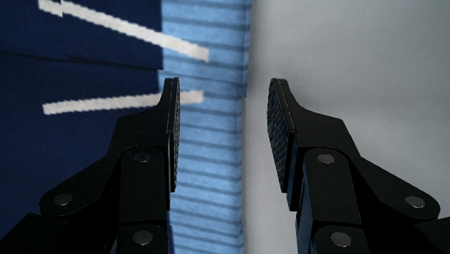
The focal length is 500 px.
> How far the fingers are from the spot at pixel (203, 171)?
a: 18 millimetres
b: 28 millimetres
c: 43 millimetres
c
